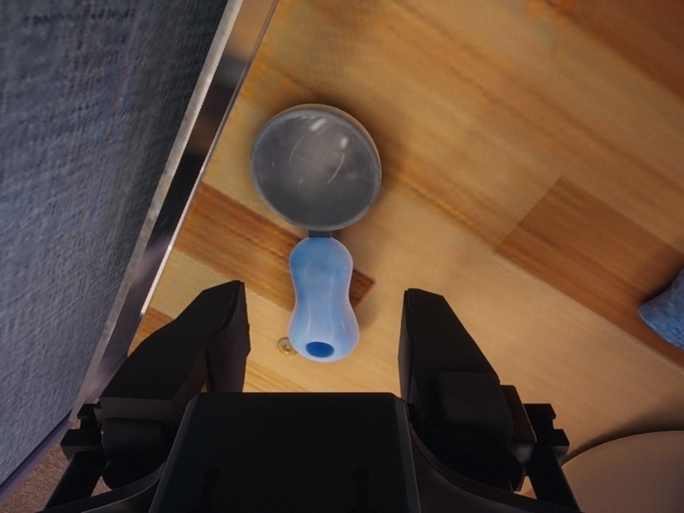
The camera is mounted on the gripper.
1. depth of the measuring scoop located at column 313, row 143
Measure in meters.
0.133 m.
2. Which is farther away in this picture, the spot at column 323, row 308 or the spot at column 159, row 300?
The spot at column 159, row 300.
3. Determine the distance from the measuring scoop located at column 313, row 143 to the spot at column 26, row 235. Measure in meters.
0.089 m.
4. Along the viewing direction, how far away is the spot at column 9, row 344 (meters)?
0.166 m.
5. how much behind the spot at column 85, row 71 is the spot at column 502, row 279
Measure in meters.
0.026 m.
